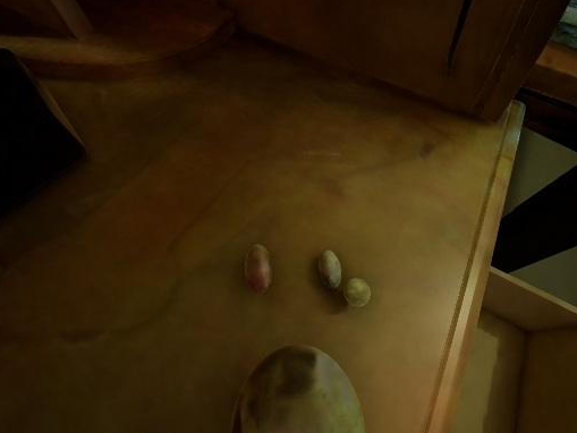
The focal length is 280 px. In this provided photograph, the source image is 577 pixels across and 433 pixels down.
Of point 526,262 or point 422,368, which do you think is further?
point 526,262

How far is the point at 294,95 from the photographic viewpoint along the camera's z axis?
234 mm

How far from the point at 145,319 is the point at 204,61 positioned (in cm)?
21.8

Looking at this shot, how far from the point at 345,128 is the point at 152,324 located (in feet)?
0.595

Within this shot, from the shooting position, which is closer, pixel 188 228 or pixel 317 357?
pixel 317 357

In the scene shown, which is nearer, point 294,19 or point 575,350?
point 294,19

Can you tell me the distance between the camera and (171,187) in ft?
0.649

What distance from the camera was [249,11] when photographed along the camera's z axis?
25.9 cm

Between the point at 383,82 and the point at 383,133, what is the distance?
6.2 cm

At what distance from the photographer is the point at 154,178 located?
201 mm

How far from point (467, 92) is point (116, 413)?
299 millimetres

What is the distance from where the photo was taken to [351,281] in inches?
5.75

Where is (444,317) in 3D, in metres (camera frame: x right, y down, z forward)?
(0.088, 0.056, 0.155)

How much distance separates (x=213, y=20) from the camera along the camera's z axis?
25.8cm

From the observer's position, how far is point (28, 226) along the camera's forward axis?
0.619 feet

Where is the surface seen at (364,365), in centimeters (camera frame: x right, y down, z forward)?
(4.0, 7.6, 14.7)

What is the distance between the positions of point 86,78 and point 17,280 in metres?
0.170

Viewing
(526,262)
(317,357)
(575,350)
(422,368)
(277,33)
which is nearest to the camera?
(317,357)

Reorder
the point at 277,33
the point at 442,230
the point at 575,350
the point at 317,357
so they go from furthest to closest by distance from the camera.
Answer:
the point at 575,350
the point at 277,33
the point at 442,230
the point at 317,357

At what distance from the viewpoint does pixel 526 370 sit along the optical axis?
0.418 metres

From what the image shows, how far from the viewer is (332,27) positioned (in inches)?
8.88

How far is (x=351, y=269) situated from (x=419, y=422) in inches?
3.05

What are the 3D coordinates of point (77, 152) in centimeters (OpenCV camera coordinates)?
(-14.1, -4.5, 20.1)
